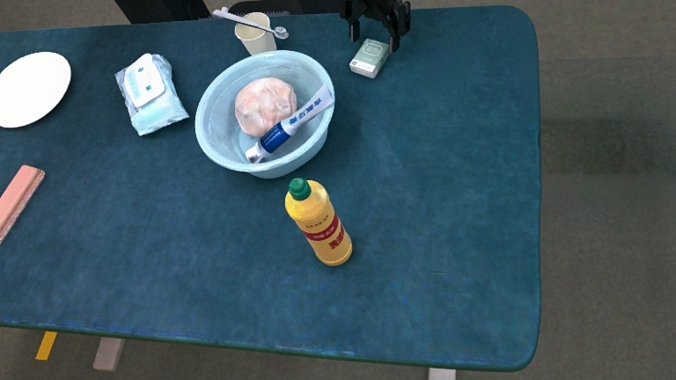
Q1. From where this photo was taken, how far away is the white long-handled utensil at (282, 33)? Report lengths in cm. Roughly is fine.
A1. approximately 117 cm

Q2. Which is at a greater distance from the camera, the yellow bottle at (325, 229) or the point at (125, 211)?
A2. the point at (125, 211)

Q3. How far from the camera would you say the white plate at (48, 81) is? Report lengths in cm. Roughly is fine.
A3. approximately 140 cm

